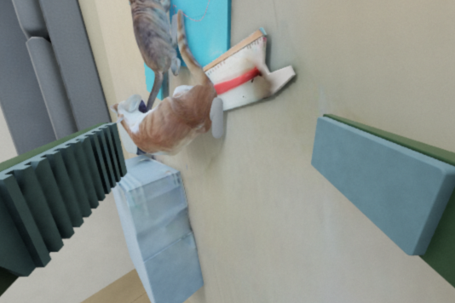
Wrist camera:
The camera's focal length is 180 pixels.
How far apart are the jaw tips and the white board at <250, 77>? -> It measures 26.7 centimetres.
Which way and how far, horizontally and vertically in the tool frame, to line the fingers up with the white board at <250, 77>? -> Shift 6.3 centimetres right and 2.4 centimetres up.
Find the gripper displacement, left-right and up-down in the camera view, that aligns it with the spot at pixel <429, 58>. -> Just 20.0 centimetres right and 4.4 centimetres up.
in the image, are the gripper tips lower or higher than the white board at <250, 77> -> In the image, the gripper tips appear lower than the white board at <250, 77>.
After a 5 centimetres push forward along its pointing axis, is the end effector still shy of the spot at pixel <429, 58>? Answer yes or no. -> yes
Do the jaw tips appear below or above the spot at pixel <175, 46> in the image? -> The jaw tips appear below the spot at pixel <175, 46> in the image.
